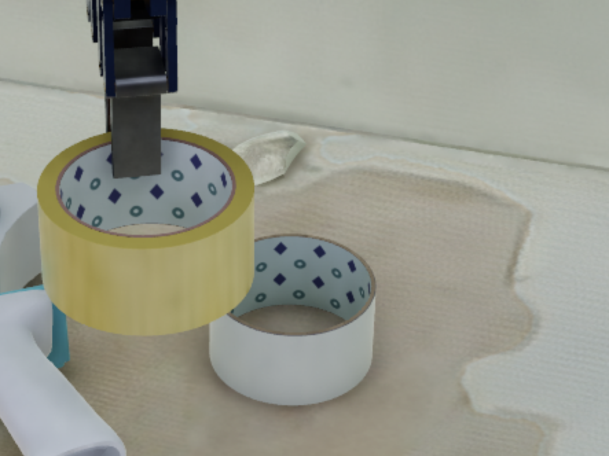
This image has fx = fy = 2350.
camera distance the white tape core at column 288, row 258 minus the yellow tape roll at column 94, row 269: 17.5 centimeters.
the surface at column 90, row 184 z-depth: 107.1 centimeters.
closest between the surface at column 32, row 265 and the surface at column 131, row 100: The surface at column 131, row 100.
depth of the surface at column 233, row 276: 103.4 centimeters.
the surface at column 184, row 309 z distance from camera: 102.4 centimeters.
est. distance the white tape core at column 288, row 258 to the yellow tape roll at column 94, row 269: 19.3 centimeters.
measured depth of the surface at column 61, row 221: 101.6 centimeters.
